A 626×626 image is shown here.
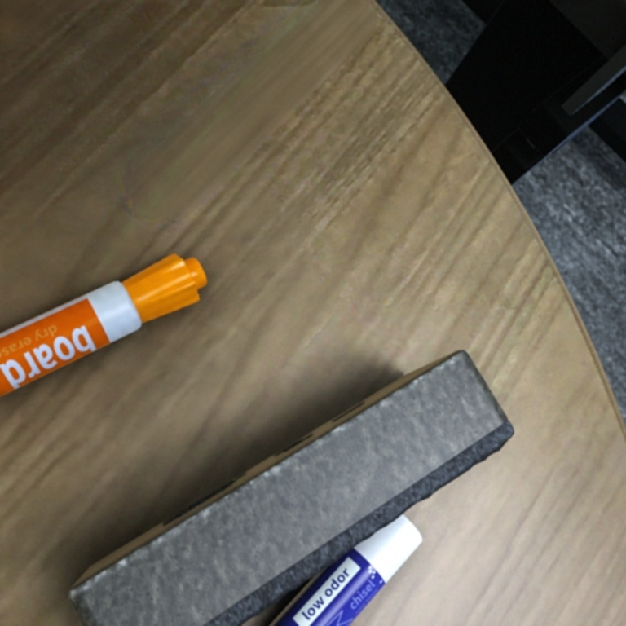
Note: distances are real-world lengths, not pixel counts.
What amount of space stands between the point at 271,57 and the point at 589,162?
1.060 m

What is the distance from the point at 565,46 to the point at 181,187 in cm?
26.3

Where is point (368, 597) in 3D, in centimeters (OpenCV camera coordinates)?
(1.7, 8.8, 20.9)

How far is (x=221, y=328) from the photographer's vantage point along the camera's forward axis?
0.235 metres

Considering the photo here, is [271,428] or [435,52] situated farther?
[435,52]

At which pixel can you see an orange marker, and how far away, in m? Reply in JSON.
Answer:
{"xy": [106, 321], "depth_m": 0.211}

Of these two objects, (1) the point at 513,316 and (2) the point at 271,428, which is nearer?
(2) the point at 271,428

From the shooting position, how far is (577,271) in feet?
3.689

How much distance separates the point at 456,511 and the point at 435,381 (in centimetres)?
6.8

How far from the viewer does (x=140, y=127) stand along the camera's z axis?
24.7 centimetres

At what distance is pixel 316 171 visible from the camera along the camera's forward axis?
258 millimetres

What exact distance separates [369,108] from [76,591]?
20.0 centimetres

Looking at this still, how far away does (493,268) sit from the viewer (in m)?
0.264

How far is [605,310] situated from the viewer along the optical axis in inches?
43.97

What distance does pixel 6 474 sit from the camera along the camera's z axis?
0.209m

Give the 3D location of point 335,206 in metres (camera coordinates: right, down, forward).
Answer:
(0.008, -0.040, 0.256)

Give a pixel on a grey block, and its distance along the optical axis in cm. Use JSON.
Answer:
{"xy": [372, 462], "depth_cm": 18.3}

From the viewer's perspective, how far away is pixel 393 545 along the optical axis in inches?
8.34

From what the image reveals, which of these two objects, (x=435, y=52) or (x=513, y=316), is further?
(x=435, y=52)
